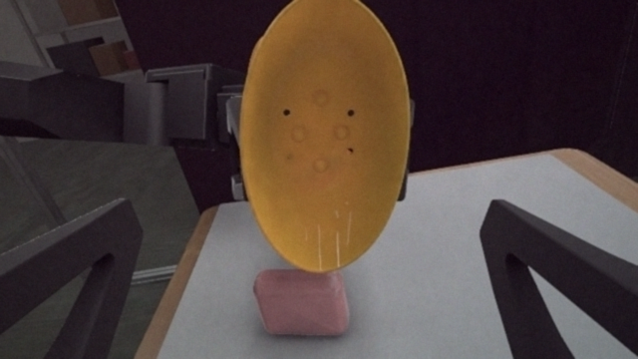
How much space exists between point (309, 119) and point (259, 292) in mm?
180

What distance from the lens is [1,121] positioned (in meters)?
0.395

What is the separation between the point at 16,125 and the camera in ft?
1.328

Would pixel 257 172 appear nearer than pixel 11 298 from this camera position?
No

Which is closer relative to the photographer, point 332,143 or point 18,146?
point 332,143

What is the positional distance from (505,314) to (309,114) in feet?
0.405

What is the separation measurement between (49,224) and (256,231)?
113.7 cm

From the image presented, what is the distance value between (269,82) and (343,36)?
39 millimetres

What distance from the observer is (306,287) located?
293mm

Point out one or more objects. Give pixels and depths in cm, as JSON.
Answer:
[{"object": "yellow soap dish", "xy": [318, 205], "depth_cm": 20.5}]

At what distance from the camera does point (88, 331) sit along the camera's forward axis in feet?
0.273

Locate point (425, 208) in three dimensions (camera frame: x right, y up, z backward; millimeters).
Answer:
(135, -37, -455)

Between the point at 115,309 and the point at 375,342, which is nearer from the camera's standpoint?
the point at 115,309

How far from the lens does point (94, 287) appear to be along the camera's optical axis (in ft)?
0.290

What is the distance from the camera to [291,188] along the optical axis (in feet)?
0.653

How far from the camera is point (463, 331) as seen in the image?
29.6cm

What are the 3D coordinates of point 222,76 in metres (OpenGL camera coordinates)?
(-0.120, 0.129, -0.448)

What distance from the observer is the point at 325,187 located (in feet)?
0.659
